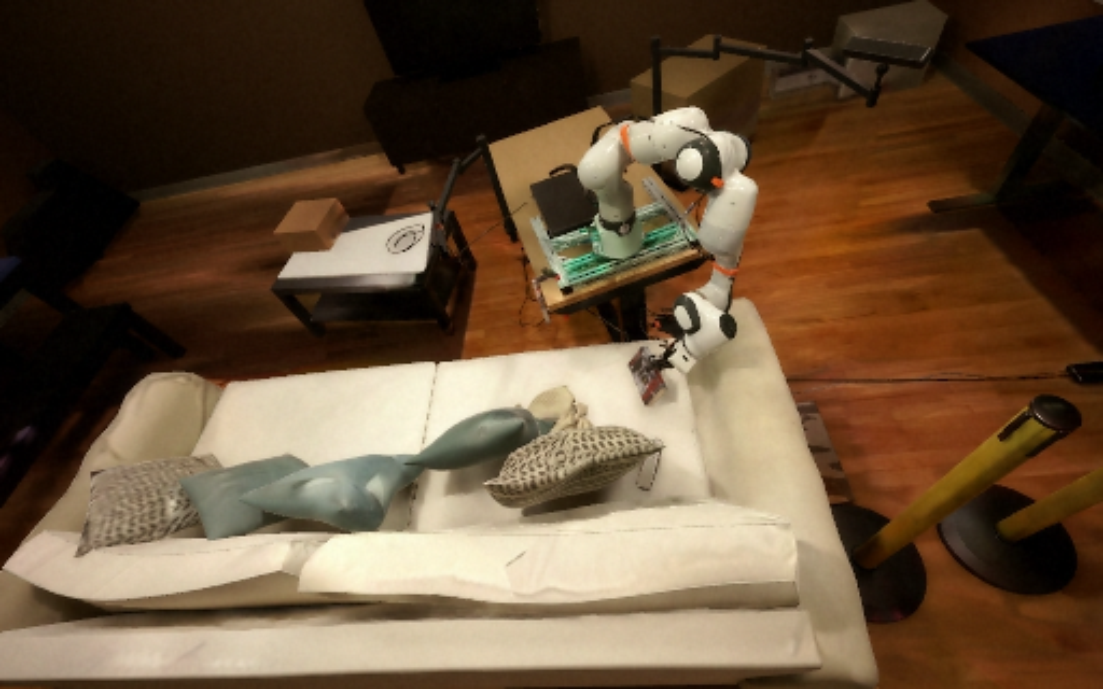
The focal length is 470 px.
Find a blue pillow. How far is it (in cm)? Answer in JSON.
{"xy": [483, 436], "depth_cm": 123.6}
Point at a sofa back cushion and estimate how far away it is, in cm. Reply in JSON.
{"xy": [731, 545], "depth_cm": 88.8}
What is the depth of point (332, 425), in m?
1.737
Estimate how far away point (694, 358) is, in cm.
132.1
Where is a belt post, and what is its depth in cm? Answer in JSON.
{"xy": [890, 560], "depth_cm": 152.5}
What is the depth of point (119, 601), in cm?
114.0
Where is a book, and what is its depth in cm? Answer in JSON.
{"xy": [649, 395], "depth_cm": 149.9}
